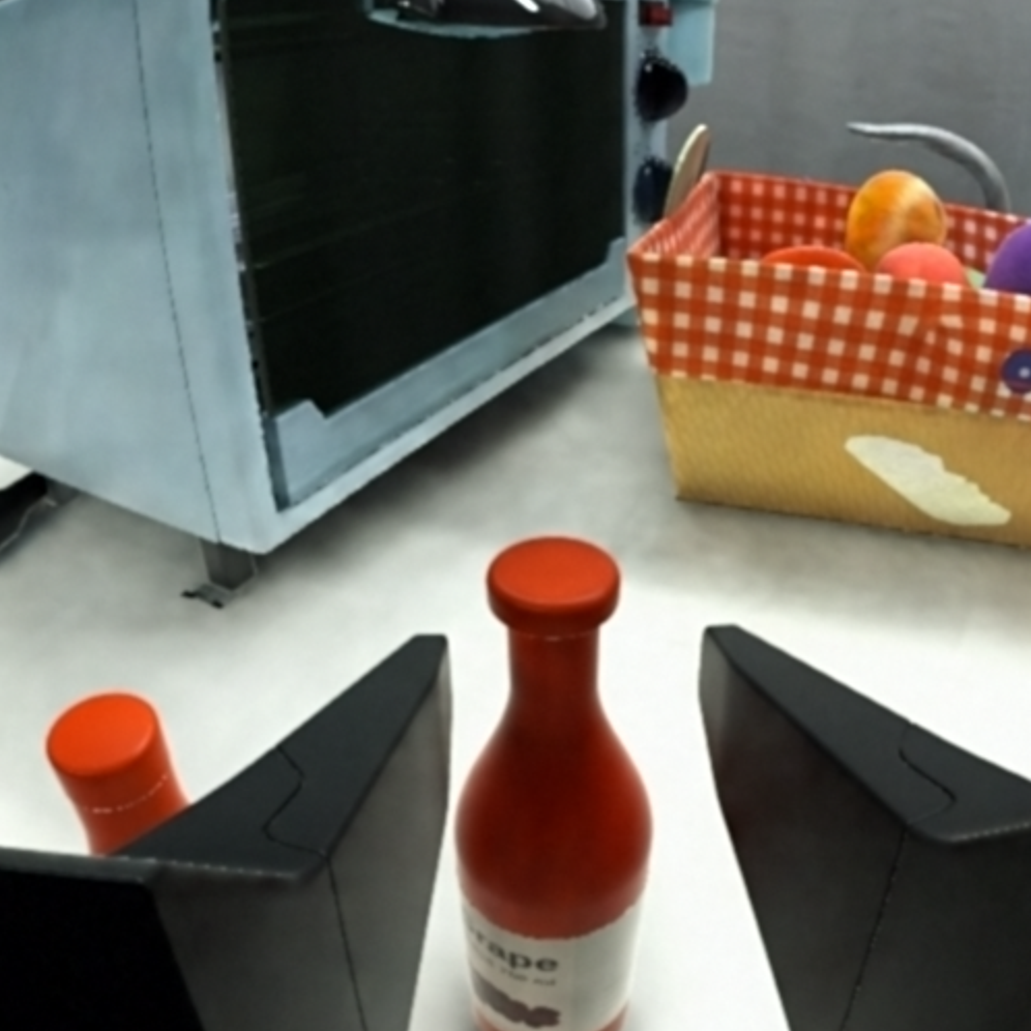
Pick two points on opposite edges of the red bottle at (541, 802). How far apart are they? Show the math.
Real size ≈ 2.9 cm
Endpoints: (457, 802), (650, 802)
Apparent size = 650 − 457 = 193 px
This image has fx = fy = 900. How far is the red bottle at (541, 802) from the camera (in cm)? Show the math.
Distance from the camera = focal length × real size / apparent size = 900 × 2.9 / 193 = 13.5 cm
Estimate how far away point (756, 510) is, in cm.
33.3
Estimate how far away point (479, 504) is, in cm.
34.4
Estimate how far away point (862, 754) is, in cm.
6.9
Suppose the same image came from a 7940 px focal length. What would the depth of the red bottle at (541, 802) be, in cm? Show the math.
Distance from the camera = focal length × real size / apparent size = 7940 × 2.9 / 193 = 119.3 cm
